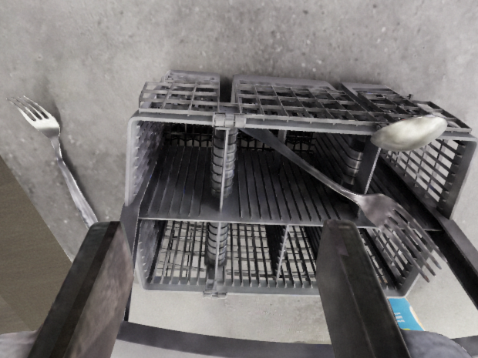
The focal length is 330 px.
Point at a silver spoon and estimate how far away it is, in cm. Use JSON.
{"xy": [383, 138], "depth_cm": 18.4}
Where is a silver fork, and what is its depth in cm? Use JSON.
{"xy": [54, 129], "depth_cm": 31.3}
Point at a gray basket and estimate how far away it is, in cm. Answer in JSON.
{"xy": [344, 146], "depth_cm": 25.0}
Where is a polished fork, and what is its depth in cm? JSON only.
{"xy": [377, 215], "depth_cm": 22.6}
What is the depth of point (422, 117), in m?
0.159
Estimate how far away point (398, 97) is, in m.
0.264
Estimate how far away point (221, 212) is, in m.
0.231
